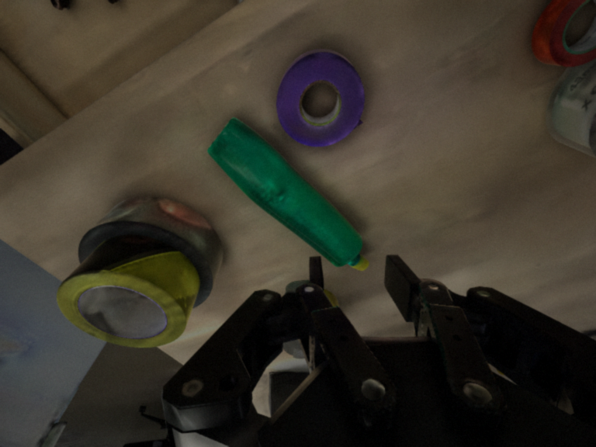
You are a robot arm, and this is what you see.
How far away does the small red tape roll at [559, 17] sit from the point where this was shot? Looks like 18.6 cm.
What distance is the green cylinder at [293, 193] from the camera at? Maybe 25.5 cm.
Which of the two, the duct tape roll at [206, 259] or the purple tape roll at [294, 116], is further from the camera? The duct tape roll is the more distant one.
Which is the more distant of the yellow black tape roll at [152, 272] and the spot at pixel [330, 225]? Looks like the spot at pixel [330, 225].
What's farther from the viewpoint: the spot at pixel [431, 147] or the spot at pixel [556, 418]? I think the spot at pixel [431, 147].
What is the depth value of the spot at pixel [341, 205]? The depth is 29.8 cm.
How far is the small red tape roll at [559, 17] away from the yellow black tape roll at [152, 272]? approx 36.5 cm
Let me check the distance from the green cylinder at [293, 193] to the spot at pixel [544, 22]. About 22.6 cm apart.
